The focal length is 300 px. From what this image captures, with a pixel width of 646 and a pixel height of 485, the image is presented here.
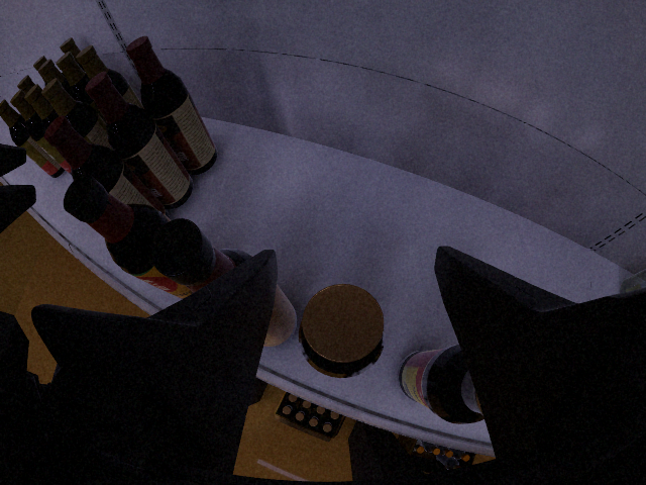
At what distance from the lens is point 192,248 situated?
0.144 m

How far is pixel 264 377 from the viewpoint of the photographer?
353mm

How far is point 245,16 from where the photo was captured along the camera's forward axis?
0.934 ft

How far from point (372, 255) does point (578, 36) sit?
0.354m

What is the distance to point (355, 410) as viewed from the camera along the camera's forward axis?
0.318 m

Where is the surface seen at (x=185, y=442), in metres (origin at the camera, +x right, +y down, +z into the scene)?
(-0.029, 0.042, 0.048)

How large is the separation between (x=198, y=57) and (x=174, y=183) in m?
0.203

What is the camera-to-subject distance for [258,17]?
282mm

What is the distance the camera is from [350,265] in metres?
0.390

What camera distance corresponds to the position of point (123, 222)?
20.9 cm

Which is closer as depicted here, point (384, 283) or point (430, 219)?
point (384, 283)

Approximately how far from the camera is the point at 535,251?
1.247 feet

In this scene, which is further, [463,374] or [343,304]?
[463,374]

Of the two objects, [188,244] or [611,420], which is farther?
[188,244]

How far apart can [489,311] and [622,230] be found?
0.476 meters

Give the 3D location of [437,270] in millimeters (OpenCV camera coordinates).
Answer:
(42, 10, 104)

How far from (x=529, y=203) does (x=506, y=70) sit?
0.733 feet
